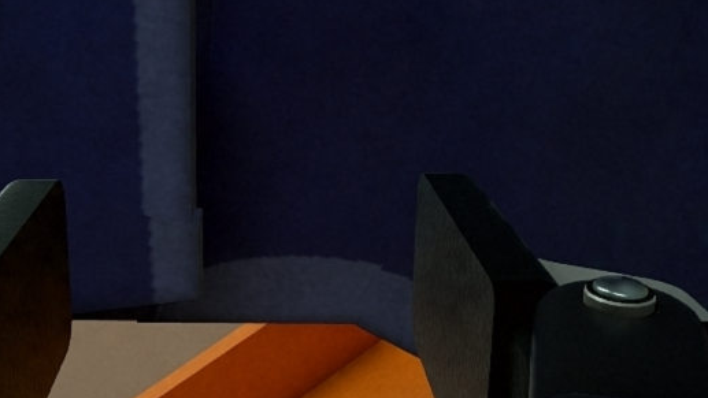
What lateral offset do the fingertips have to make up to be aligned with pixel (678, 177)?
a. left 138mm
b. right 138mm
b
remaining fingertip advance to pixel (678, 177)?
a. 95mm
b. 650mm
c. 180mm
d. 342mm
c
Sideways, where's pixel (664, 212) compared to the fingertips?
a. left 135mm
b. right 135mm
b
how far ahead of the gripper tips is pixel (664, 212) along its axis
a. 331mm
b. 181mm
c. 606mm
d. 1109mm
b
